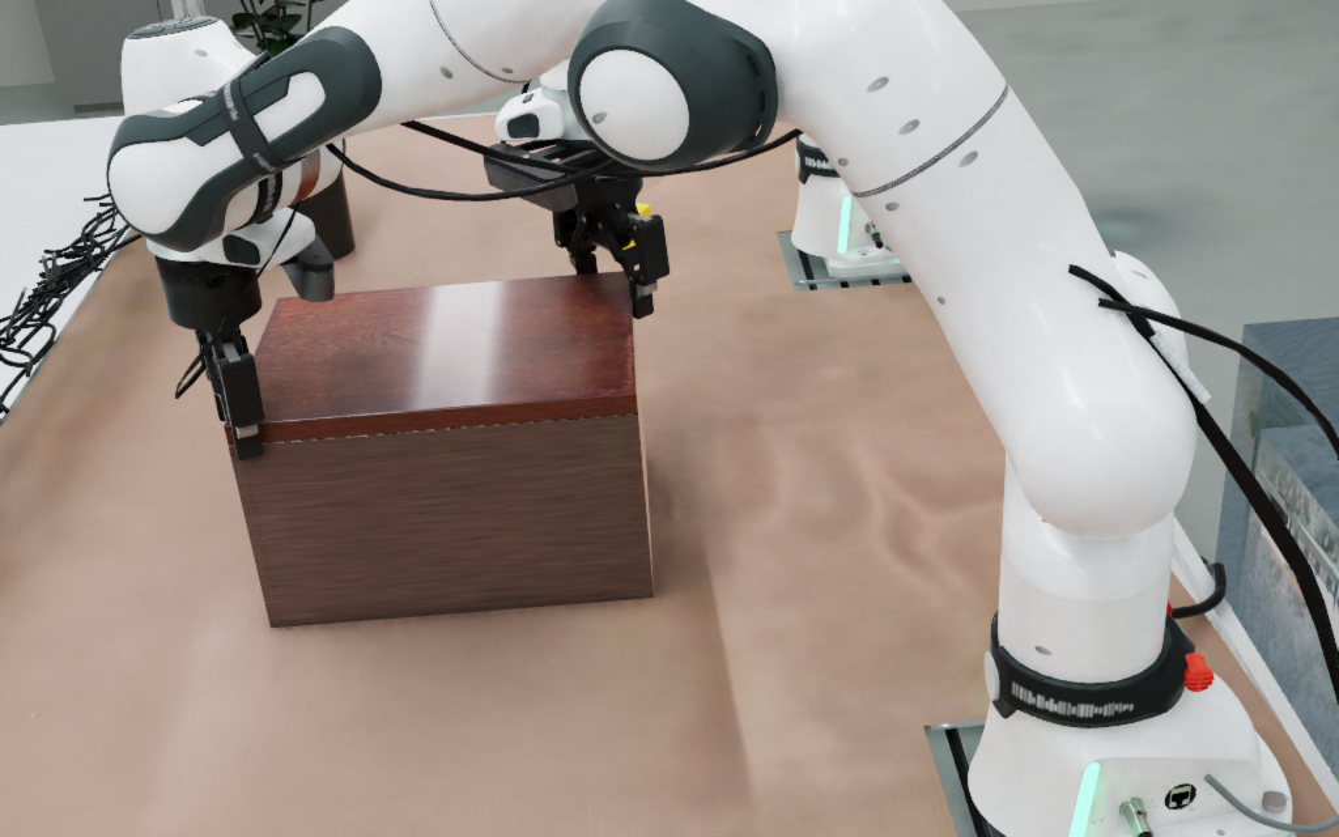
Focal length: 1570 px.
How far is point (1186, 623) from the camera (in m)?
1.332
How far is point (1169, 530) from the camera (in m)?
1.023
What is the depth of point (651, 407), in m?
1.729
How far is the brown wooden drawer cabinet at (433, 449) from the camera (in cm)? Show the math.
True size ≈ 34.8 cm
Edges: (232, 466), (643, 433)
Apparent size = √((643 - 232)² + (466 - 433)²) = 412 px
Distance from the camera = focal length · true size / apparent size = 1570 · 34.8 / 412 = 132.6 cm
